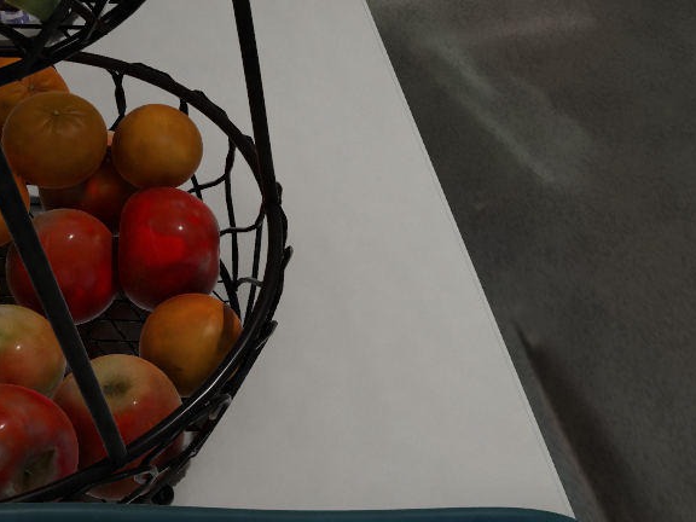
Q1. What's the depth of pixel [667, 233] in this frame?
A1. 1.85 m.

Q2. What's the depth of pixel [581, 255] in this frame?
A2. 1.80 m.

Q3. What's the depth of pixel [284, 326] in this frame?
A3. 0.55 m.

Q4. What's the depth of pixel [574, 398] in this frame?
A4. 1.58 m.

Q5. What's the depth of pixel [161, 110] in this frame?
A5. 0.51 m.

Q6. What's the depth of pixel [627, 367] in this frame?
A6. 1.63 m.

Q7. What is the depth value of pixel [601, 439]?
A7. 1.53 m.

